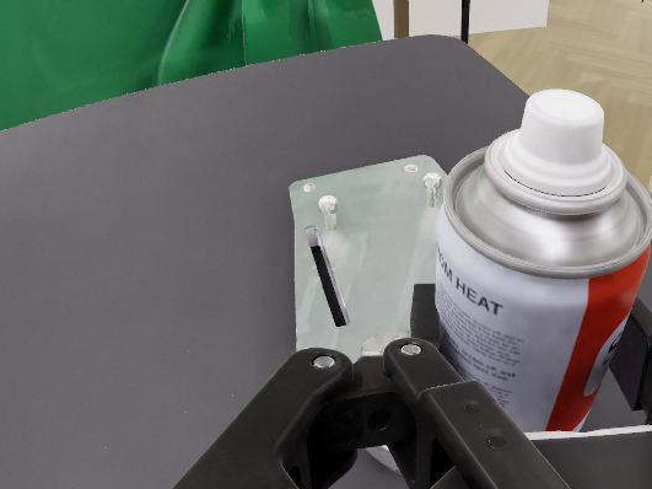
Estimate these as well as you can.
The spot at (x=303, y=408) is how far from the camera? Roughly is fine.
~10 centimetres
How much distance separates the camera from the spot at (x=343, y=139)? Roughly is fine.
~55 centimetres
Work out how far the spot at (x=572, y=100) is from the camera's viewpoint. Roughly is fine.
~11 centimetres
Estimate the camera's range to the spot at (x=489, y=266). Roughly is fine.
~11 centimetres
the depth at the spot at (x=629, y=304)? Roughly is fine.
~12 centimetres
